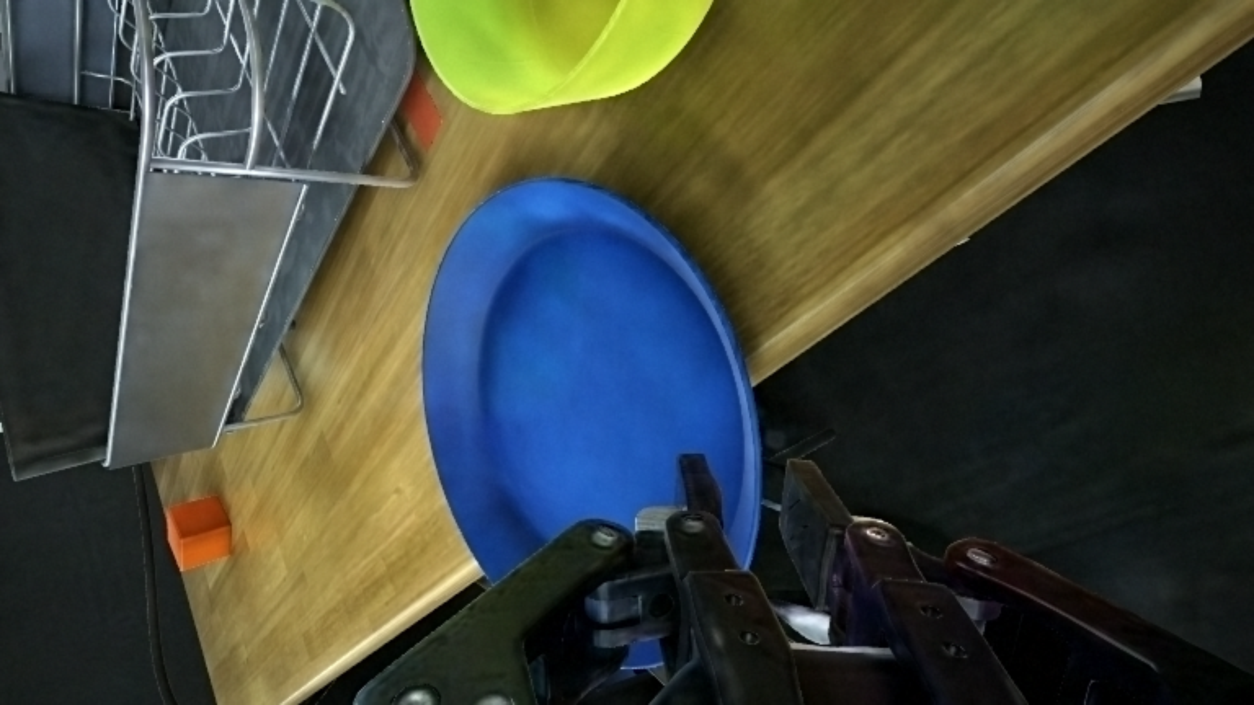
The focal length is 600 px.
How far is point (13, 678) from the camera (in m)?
0.794
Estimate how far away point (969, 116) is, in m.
0.146
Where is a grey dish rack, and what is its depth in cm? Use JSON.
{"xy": [186, 368], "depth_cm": 33.3}
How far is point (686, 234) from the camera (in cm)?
20.6
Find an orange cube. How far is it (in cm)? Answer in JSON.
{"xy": [209, 536], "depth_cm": 65.4}
